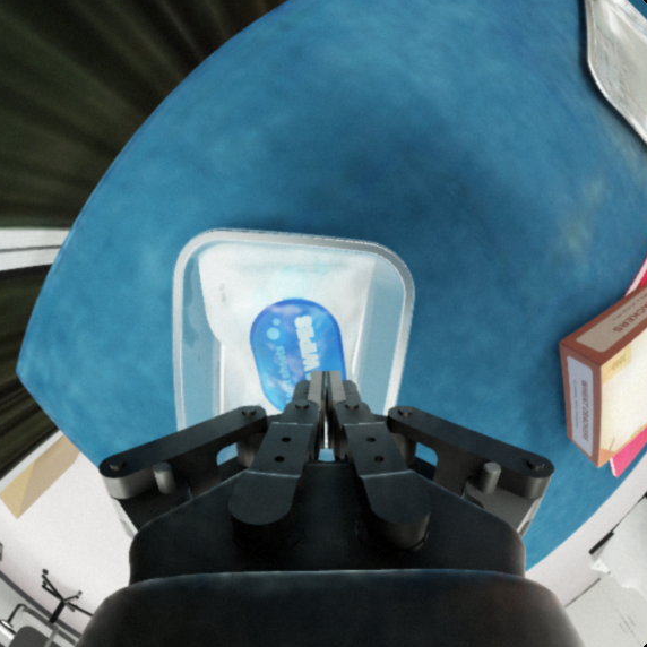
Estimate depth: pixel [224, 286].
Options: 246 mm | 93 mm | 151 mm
151 mm
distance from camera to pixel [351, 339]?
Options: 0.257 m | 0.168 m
0.168 m
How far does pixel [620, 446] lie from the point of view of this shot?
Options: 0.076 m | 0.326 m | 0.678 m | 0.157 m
0.157 m
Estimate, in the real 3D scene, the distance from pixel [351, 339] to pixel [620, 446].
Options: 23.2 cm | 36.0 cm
23.2 cm
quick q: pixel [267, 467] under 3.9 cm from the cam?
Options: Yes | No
No
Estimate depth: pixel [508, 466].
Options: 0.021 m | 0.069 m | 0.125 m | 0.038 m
0.069 m
